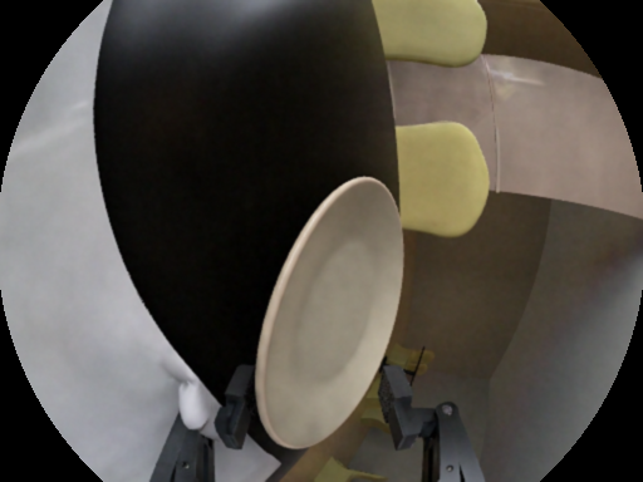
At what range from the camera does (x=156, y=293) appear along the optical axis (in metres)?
0.052

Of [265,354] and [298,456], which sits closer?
[265,354]

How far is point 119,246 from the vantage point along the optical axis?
4.2 cm

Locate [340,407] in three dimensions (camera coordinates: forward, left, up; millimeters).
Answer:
(136, -15, -125)

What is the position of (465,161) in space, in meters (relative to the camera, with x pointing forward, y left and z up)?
(0.648, -0.511, 0.284)

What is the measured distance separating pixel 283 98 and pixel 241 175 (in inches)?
1.67

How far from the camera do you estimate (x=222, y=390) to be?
0.236 ft

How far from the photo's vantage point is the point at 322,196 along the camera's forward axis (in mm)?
118

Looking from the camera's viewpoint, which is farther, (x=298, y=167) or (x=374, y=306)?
(x=374, y=306)

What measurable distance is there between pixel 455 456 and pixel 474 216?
2.783ft

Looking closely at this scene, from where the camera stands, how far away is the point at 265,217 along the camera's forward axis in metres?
0.087

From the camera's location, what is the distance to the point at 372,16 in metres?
0.163

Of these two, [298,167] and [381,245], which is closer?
[298,167]

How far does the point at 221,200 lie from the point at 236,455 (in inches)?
4.84

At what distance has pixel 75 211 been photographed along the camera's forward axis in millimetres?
29

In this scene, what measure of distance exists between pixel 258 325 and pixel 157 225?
0.058m

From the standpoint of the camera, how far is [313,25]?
0.297 feet
